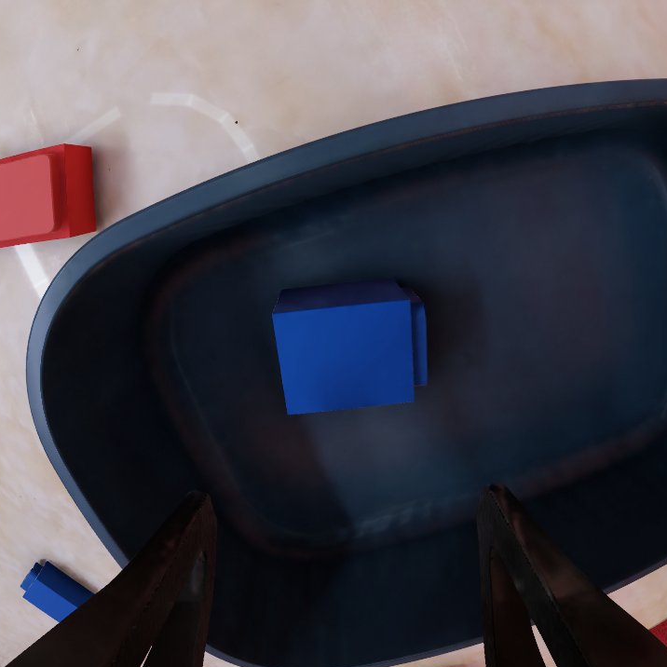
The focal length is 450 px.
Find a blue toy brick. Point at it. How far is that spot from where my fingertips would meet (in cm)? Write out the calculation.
Where the fingertips would meet: at (345, 511), depth ~ 10.1 cm
Blue toy brick: at (351, 324), depth ~ 12.5 cm
Ahead = object depth - fingertip depth = 12.5 - 10.1 = 2.4 cm
Right of the fingertips ~ 0.3 cm
Down from the fingertips ~ -4.5 cm
Distance = sqrt(ahead**2 + right**2 + down**2) = sqrt(2.4**2 + 0.3**2 + (-4.5)**2) = 5.1 cm
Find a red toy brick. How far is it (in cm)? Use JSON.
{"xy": [30, 200], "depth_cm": 11.8}
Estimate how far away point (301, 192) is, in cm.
11.6
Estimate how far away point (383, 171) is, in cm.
12.4
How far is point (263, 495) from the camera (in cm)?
18.4
